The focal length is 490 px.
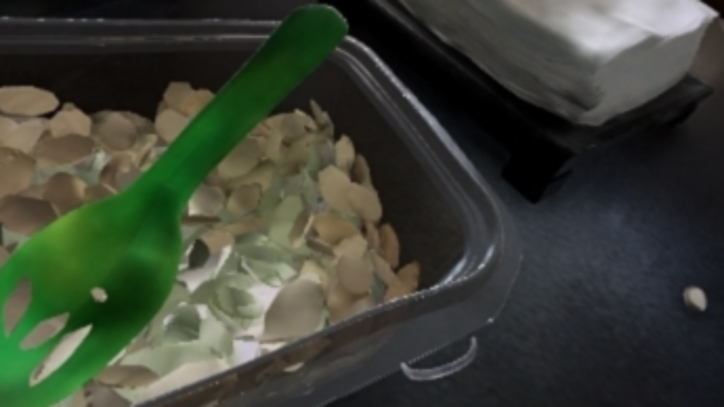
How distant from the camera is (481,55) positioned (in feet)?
0.894

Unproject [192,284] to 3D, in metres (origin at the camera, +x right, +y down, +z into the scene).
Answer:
(-0.047, 0.022, 0.161)

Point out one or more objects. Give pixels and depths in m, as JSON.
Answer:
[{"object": "black napkin holder", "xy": [546, 154], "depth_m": 0.230}]

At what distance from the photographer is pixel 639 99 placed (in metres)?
0.277

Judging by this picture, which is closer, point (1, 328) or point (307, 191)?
point (1, 328)

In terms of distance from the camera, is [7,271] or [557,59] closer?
[7,271]

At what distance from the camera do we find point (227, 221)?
6.75 inches

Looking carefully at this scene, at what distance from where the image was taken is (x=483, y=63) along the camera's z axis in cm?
27.7

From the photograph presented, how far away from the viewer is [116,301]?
129 mm

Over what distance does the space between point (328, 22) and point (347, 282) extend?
102 mm

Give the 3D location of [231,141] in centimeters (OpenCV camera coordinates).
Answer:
(-3.5, -1.9, 14.7)

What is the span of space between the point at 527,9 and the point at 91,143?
0.690 ft

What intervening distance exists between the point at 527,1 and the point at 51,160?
0.742 ft

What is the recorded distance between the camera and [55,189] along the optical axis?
14.9cm

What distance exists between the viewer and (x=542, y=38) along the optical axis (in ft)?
0.776

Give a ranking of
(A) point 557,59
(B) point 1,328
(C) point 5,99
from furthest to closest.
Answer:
(A) point 557,59 > (C) point 5,99 > (B) point 1,328

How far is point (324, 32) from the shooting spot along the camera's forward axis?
184mm
